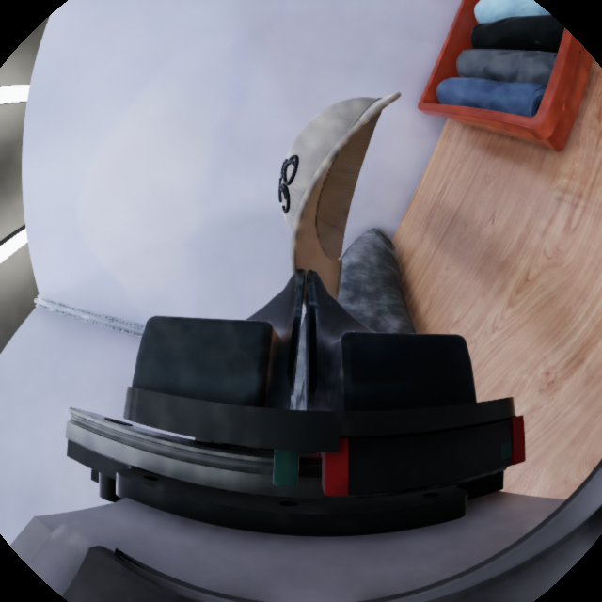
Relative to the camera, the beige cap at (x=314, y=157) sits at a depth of 0.167 meters.
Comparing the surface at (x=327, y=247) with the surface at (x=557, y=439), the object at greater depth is the surface at (x=327, y=247).
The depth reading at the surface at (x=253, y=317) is 0.079 meters.
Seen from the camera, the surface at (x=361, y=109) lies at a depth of 0.161 meters.
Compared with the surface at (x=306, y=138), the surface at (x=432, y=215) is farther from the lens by 0.250 meters.
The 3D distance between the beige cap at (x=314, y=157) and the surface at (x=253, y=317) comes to 0.140 meters.
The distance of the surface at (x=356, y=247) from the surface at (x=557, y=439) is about 0.441 meters.
